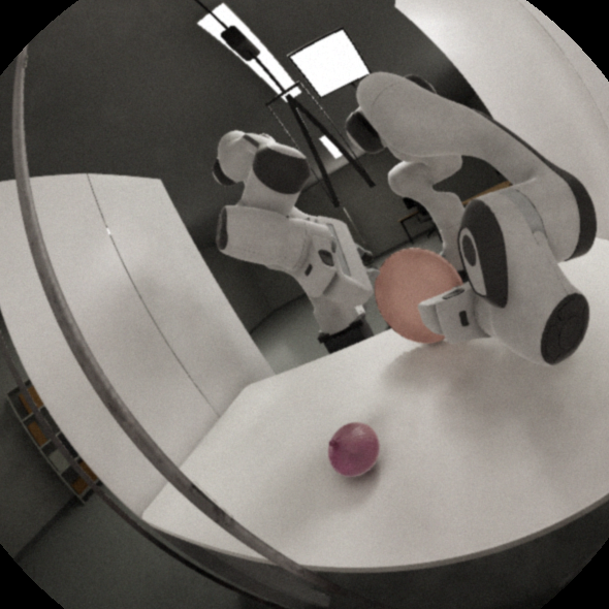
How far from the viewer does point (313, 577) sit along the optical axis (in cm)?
18.8

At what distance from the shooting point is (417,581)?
0.455m

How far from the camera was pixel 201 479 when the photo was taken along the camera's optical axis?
455mm

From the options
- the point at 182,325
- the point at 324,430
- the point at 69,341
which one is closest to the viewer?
the point at 69,341

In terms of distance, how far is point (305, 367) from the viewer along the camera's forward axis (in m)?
0.780

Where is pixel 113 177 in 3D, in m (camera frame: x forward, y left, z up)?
(0.717, 0.709, 0.478)

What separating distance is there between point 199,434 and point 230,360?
0.317 m

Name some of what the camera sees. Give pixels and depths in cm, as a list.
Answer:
- onion (357, 455): 27.8 cm

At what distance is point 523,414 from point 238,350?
0.928m

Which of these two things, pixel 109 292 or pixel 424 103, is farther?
pixel 109 292

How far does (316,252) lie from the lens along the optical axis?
0.389 meters

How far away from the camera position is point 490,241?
0.610 feet

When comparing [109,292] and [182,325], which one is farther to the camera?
[182,325]

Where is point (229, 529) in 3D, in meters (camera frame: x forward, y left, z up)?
(0.161, 0.064, -0.192)

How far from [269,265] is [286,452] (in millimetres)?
586

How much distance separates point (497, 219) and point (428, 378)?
31.1cm

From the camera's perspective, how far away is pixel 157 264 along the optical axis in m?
0.792

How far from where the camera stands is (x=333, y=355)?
748 millimetres
